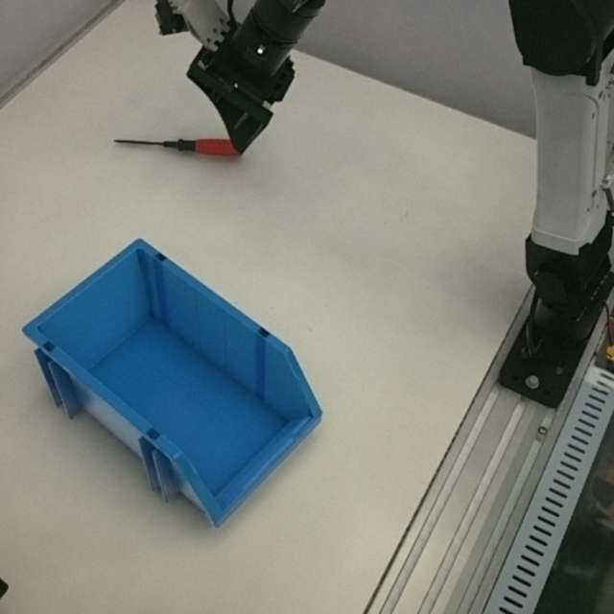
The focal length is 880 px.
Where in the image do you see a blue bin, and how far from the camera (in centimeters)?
(226,437), 87.3 centimeters

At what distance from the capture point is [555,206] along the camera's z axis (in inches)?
32.14

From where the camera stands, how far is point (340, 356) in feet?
3.076

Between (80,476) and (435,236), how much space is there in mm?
483

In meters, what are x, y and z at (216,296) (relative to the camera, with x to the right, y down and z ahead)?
(-0.086, -0.010, 0.840)

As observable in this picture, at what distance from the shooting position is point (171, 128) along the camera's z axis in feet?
3.731

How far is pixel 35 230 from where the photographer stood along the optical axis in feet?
3.379

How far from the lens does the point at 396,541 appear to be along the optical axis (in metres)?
0.819

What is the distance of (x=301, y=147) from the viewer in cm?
112.2

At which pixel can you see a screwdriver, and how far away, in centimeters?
(216,144), 109.2 centimeters

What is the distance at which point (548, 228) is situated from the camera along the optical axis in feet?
2.739

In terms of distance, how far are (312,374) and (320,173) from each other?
0.294m

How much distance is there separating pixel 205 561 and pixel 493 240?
499 mm

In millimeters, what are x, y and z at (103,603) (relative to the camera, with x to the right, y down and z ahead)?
(-180, 262, 778)

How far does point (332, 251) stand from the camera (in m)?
1.022

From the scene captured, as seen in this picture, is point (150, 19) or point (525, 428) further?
point (150, 19)

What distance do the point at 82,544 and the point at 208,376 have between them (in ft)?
0.681

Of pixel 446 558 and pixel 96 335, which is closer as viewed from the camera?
pixel 446 558

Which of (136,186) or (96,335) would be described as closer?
(96,335)
